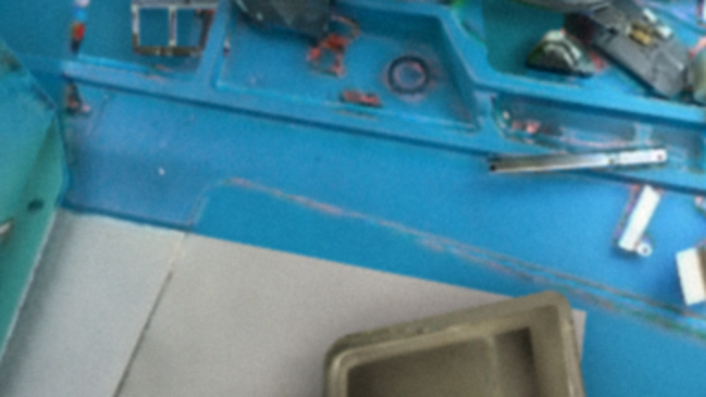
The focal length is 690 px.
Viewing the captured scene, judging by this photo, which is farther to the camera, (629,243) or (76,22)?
(76,22)

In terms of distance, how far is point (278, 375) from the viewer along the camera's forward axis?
174 mm

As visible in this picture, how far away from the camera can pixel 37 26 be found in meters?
0.206

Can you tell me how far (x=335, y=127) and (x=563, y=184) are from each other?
2.54 inches

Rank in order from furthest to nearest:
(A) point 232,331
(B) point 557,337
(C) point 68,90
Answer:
1. (C) point 68,90
2. (A) point 232,331
3. (B) point 557,337

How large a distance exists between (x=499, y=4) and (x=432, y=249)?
0.080 meters

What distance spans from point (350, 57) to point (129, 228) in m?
0.079

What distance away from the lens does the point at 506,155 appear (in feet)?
0.613

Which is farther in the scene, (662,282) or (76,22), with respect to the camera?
(76,22)

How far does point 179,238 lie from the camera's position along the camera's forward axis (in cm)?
18.5

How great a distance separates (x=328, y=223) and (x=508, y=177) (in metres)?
0.051

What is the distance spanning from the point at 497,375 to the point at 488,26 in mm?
102

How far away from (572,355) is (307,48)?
11.3 centimetres

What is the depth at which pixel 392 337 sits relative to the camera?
0.148m

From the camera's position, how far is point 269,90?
0.199 m

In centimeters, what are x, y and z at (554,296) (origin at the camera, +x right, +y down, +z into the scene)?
(4.3, 2.1, 15.0)

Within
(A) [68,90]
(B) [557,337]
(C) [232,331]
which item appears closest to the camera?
(B) [557,337]

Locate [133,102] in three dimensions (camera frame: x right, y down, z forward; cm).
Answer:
(-6.3, -2.8, 19.8)

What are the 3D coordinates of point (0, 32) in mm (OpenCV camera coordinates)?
(-106, -50, 205)

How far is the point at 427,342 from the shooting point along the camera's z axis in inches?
6.15

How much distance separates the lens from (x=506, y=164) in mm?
183

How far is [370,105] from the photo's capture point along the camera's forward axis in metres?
0.197
